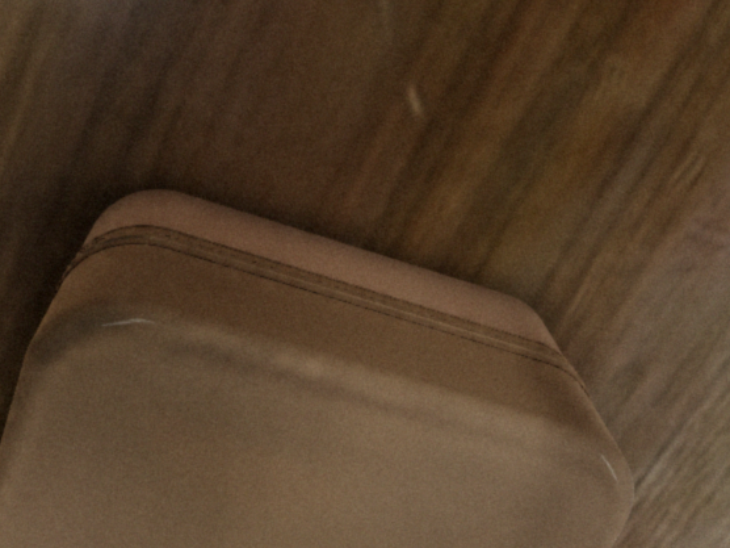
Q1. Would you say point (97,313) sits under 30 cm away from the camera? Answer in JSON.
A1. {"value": true}

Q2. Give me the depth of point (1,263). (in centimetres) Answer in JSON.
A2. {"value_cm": 17}

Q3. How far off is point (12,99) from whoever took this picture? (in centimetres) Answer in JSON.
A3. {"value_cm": 16}

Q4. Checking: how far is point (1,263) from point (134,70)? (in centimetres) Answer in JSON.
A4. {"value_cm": 5}

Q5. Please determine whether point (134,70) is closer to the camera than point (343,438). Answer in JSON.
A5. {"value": false}

